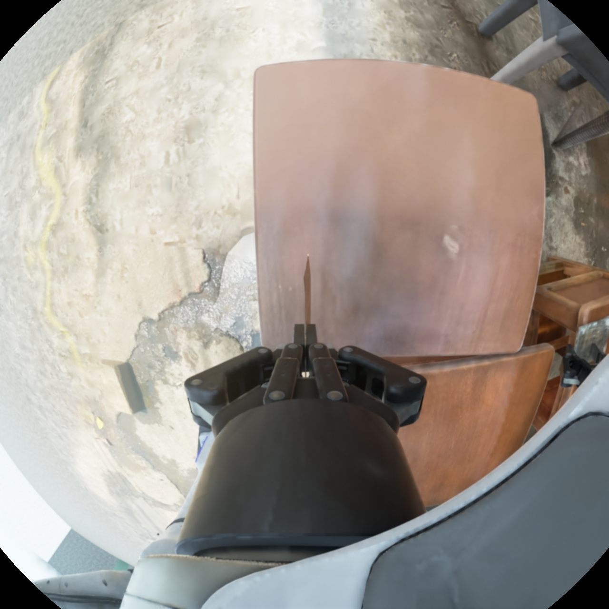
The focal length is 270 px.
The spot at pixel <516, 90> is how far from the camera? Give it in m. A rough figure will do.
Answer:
Approx. 0.20 m
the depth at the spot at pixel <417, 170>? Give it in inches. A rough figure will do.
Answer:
Approx. 11 in
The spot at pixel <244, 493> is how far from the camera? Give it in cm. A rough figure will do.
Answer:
Approx. 5 cm
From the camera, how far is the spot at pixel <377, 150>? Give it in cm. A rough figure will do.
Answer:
Approx. 27 cm
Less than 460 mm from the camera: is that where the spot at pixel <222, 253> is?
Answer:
No
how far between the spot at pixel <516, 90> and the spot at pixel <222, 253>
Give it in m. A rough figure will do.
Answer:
Approx. 0.84 m
